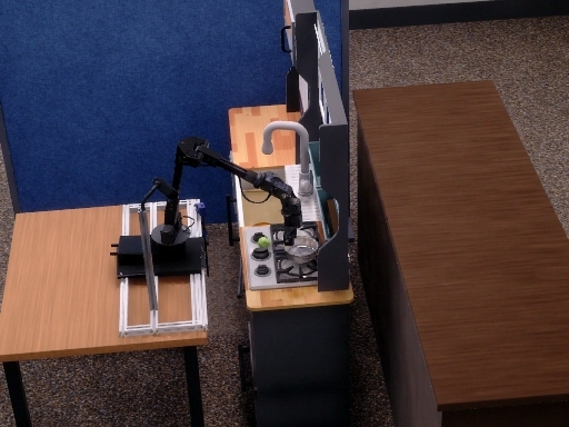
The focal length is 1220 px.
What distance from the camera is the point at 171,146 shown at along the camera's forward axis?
169.61 inches

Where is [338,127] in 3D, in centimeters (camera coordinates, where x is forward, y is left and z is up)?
(305.8, -13.5, 21.6)

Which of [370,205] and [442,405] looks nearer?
[442,405]

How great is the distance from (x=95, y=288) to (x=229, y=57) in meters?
1.095

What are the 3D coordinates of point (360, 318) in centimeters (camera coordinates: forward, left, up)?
(407.8, -25.4, -35.1)

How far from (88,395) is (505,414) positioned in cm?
150.7

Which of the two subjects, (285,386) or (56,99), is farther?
(56,99)

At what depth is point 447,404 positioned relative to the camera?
9.054ft

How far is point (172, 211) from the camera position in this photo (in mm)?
3363

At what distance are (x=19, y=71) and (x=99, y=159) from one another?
1.407 ft

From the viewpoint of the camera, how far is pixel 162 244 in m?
3.378

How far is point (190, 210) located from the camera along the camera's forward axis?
367.3cm

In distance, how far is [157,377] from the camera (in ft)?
12.703

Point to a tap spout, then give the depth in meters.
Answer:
(269, 128), 3.635 meters

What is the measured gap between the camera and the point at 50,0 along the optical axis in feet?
13.000

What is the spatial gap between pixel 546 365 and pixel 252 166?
4.448 feet

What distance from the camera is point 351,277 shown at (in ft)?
13.994

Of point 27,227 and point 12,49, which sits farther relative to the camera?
point 12,49
